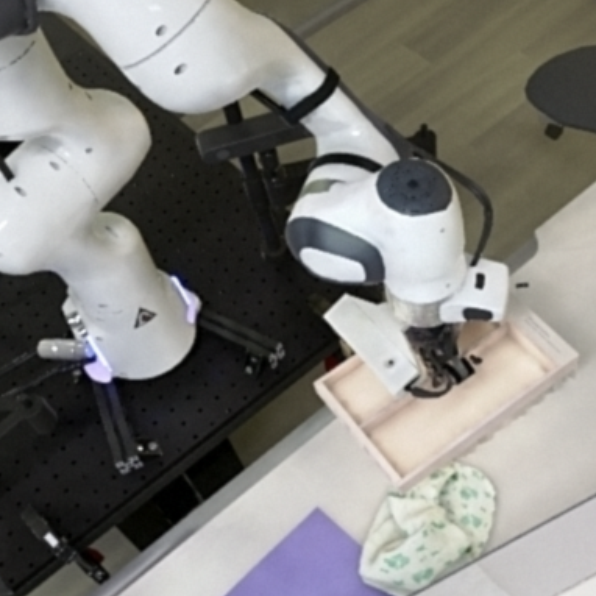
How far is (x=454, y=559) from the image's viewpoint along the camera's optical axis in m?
1.046

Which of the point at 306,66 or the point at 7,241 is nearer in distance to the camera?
the point at 306,66

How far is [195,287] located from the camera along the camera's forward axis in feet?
4.523

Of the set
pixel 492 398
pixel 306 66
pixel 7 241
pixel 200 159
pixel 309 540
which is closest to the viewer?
pixel 306 66

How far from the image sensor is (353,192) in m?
0.822

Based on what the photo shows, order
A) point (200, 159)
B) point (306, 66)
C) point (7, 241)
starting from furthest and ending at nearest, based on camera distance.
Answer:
point (200, 159) → point (7, 241) → point (306, 66)

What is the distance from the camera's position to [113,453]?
1.192 m

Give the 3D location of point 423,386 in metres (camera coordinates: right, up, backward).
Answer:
(0.157, -0.110, -1.057)

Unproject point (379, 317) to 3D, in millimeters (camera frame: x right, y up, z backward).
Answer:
(89, -21, -924)

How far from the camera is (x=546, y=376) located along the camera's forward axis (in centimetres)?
102.5

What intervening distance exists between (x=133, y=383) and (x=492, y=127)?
5.242ft

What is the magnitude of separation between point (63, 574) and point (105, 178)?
4.074 ft

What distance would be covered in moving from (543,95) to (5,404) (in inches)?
53.86

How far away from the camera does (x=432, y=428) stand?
1.044 metres

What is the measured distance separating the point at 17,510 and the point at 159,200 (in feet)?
1.877

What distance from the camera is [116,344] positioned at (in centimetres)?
119.4

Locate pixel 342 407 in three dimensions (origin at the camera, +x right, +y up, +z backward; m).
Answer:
(0.056, -0.136, -1.056)

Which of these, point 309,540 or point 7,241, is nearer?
point 7,241

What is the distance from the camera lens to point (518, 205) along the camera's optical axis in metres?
2.325

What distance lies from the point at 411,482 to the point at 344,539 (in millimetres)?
180

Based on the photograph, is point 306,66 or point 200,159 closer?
point 306,66

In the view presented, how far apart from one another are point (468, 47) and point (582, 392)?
5.929 feet

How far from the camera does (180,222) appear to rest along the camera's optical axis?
1.467 meters
